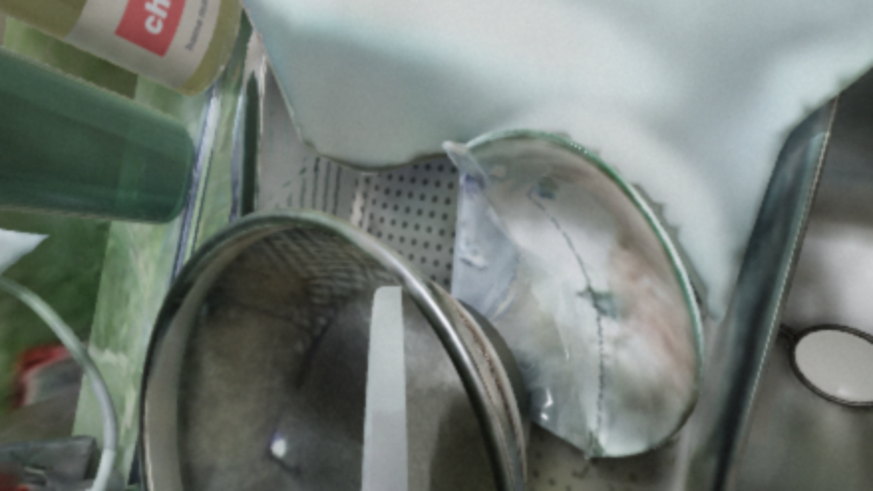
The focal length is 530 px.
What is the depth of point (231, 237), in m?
0.19
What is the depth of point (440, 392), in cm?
21.8
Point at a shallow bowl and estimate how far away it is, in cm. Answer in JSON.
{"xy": [527, 227], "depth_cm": 20.2}
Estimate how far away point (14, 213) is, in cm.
29.5
